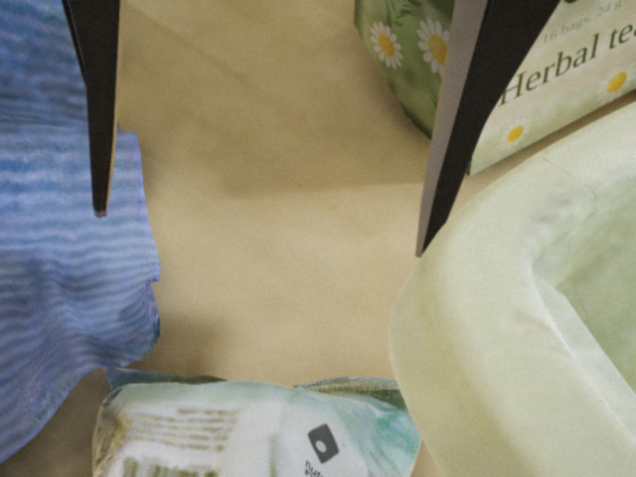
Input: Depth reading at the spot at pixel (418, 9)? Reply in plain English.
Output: From where the picture was taken, the spot at pixel (418, 9) is about 54.2 cm away.
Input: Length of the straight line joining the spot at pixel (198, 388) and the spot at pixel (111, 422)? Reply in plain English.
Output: As the crow flies, the spot at pixel (198, 388) to the spot at pixel (111, 422) is 2.3 cm.
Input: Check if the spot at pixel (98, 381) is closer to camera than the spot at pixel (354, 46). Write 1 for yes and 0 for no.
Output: 1
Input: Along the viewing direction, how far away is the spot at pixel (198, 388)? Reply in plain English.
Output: The spot at pixel (198, 388) has a depth from the camera of 44.4 cm.
